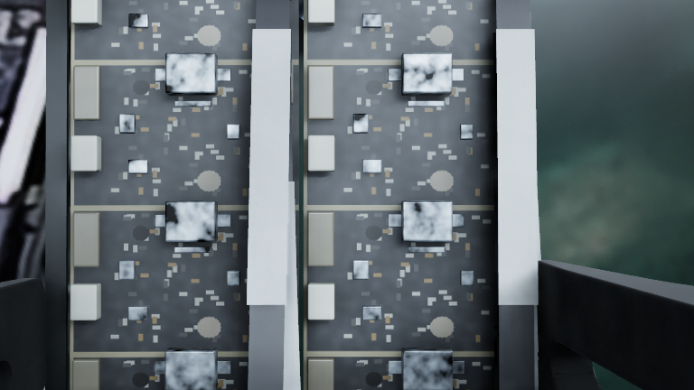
What distance separates the spot at pixel (352, 30) from the camera?
a: 593 mm
b: 272 mm
c: 125 mm
d: 57 mm
Answer:
c
What distance separates the spot at pixel (354, 343) from the camera?
a: 240 mm
b: 124 mm
c: 463 mm
Answer:
b
What distance separates the spot at pixel (407, 104) from the camera?
a: 67 mm
b: 36 mm
c: 124 mm
Answer:
c
What distance separates the spot at pixel (43, 186) from the camera?
a: 109 mm
b: 177 mm
Answer:
b
What distance separates the spot at pixel (425, 57) from the camera?
a: 122 mm
b: 253 mm
c: 1088 mm
d: 525 mm
Answer:
a
